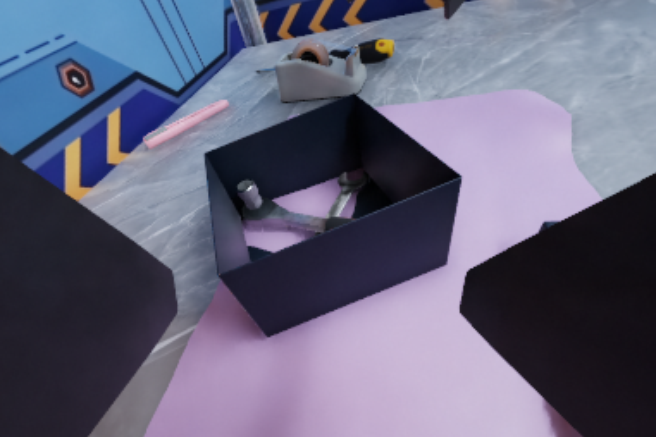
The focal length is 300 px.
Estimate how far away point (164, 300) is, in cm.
6.7
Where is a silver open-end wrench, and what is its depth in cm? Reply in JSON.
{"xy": [360, 184], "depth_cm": 25.3}
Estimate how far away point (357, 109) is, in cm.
23.4
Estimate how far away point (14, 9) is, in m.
0.342
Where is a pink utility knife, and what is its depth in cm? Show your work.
Pixel: (176, 128)
Endpoints: (146, 143), (228, 102)
Apparent size = sqrt((228 - 146)**2 + (143 - 102)**2) = 92 px
True size ~ 14.1 cm
Depth = focal length * true size / apparent size = 300 * 14.1 / 92 = 46.0 cm
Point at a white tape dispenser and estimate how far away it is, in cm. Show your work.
Pixel: (319, 71)
Endpoints: (275, 73), (363, 64)
Apparent size = sqrt((363 - 275)**2 + (73 - 64)**2) = 88 px
True size ~ 11.7 cm
Depth = focal length * true size / apparent size = 300 * 11.7 / 88 = 39.9 cm
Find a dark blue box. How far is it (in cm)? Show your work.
Pixel: (328, 279)
Endpoints: (215, 253), (442, 161)
Apparent size = sqrt((442 - 215)**2 + (253 - 161)**2) = 245 px
True size ~ 13.1 cm
Depth = focal length * true size / apparent size = 300 * 13.1 / 245 = 16.0 cm
